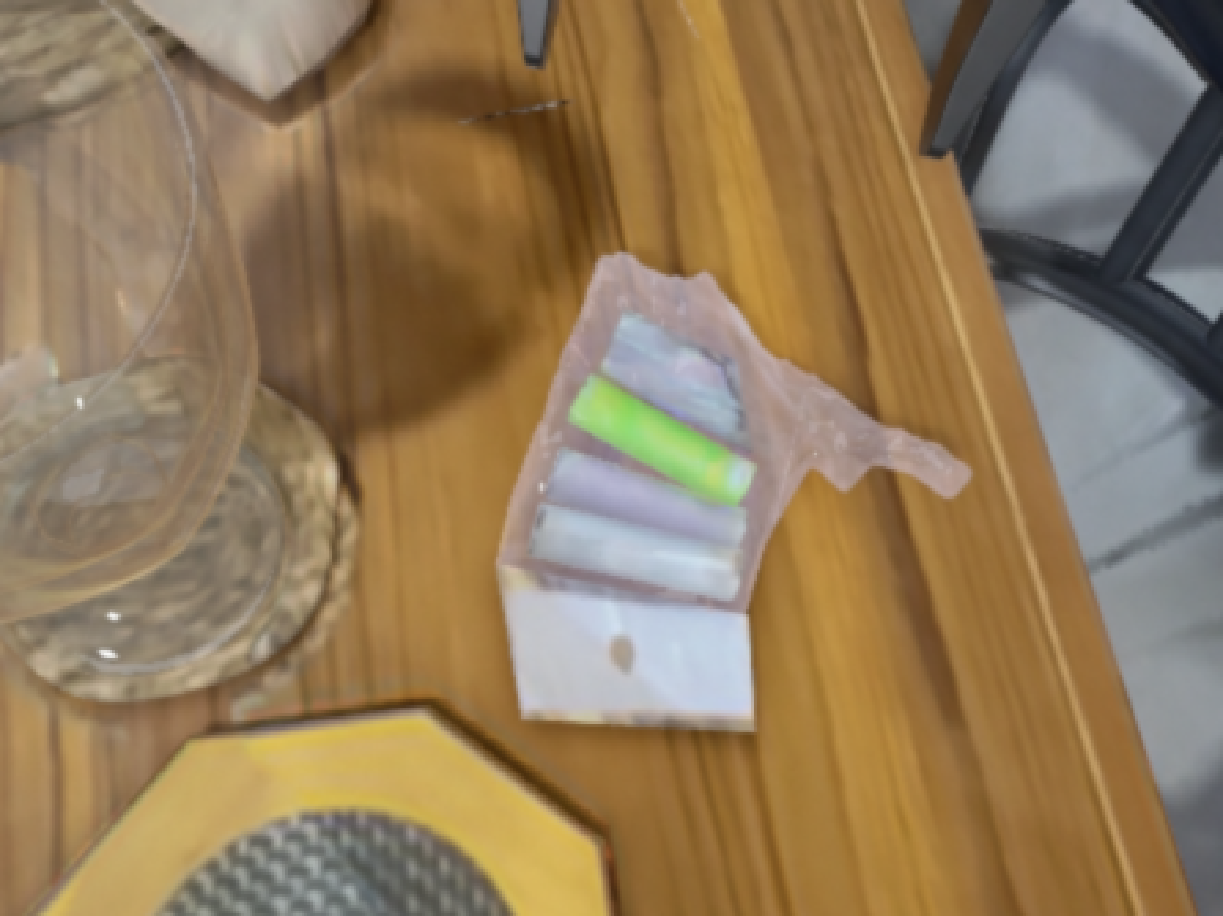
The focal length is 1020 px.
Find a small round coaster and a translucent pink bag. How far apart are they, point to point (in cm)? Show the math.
Small round coaster: at (311, 495), depth ≈ 27.5 cm
Translucent pink bag: at (648, 489), depth ≈ 27.3 cm
Offset in the image plane ≈ 9.0 cm
Depth offset = 27.5 - 27.3 = 0.2 cm
Distance = sqrt(offset in the image plane^2 + depth offset^2) = sqrt(9.0^2 + 0.2^2) = 9.0 cm
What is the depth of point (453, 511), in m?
0.288
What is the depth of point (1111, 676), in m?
0.312
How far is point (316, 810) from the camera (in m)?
0.251
